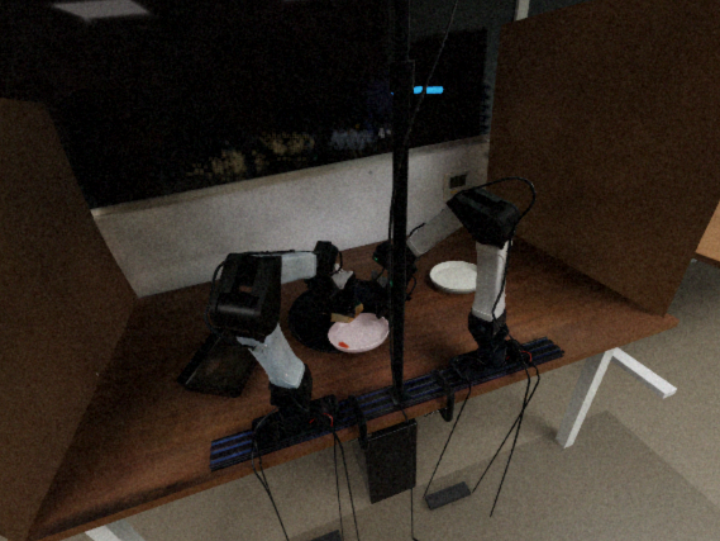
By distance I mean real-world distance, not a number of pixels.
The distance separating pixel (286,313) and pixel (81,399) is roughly 0.60 m.
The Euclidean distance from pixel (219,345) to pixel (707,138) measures 1.36 m.
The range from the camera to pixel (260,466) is 0.70 m.
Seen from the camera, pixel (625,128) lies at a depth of 0.92 m.
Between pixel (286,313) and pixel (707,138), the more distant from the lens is pixel (286,313).
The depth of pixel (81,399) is 0.83 m.
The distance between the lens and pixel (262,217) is 1.25 m.
